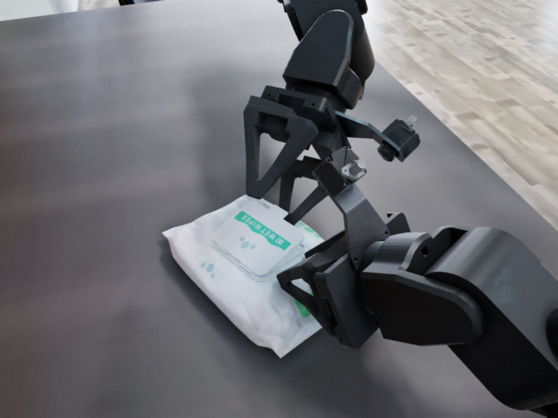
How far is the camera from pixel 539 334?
0.997ft

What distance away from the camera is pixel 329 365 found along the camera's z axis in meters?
0.458

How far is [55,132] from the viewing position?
80.3cm

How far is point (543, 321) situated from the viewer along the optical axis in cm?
31.0

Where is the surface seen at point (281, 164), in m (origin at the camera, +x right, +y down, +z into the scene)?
(0.002, -0.038, 0.447)

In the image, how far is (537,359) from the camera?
0.302 m

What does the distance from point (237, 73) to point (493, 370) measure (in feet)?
2.397

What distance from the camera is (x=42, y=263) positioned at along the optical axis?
577 millimetres

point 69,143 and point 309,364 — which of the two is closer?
point 309,364

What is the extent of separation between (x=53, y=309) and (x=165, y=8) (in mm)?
922

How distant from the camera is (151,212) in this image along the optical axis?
63.8cm

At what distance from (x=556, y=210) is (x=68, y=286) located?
1.680m

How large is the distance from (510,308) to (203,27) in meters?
0.984

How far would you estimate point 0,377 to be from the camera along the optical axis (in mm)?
464

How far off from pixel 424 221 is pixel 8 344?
1.464 feet

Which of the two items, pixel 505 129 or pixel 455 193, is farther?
pixel 505 129

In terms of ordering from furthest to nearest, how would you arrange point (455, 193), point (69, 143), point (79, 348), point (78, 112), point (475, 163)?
1. point (78, 112)
2. point (69, 143)
3. point (475, 163)
4. point (455, 193)
5. point (79, 348)

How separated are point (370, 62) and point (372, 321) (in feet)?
0.871

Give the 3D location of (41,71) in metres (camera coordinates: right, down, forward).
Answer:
(-0.444, -0.257, 0.986)

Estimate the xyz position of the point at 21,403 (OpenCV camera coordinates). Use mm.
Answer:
(-216, 163, 444)

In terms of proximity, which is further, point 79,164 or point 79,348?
point 79,164

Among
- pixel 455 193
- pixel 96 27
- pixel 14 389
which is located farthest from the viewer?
pixel 96 27

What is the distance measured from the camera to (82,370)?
466 mm
